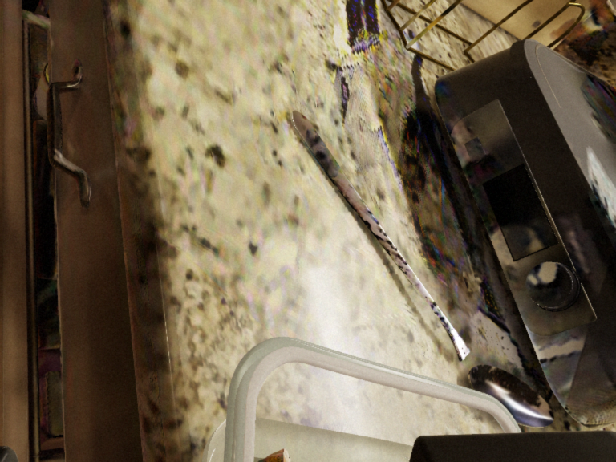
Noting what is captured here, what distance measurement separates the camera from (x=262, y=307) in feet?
0.948

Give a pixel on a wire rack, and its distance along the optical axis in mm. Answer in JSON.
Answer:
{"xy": [400, 31], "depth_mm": 536}

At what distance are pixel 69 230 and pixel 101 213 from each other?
5.9 centimetres

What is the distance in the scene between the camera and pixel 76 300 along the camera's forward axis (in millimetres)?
394

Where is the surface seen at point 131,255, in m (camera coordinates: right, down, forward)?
(-0.083, 0.011, 0.273)

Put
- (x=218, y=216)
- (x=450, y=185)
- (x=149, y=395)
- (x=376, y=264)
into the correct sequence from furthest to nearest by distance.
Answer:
(x=450, y=185), (x=376, y=264), (x=218, y=216), (x=149, y=395)

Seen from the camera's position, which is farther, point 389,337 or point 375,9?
point 375,9

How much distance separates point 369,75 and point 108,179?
0.219m

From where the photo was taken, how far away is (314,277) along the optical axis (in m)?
0.322

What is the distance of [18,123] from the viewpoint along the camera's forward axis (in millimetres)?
479

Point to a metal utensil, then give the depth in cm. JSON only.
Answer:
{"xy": [349, 191], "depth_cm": 37.1}

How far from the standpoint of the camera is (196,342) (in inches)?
10.09

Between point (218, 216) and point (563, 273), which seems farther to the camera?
point (563, 273)

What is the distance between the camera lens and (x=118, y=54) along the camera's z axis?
316 mm

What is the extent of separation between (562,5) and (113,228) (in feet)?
2.107

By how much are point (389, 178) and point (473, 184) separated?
71 mm

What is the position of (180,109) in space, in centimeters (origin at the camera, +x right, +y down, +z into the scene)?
(-6.9, -6.6, 31.5)

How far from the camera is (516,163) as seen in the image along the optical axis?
0.423 m

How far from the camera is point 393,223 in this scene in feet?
1.293
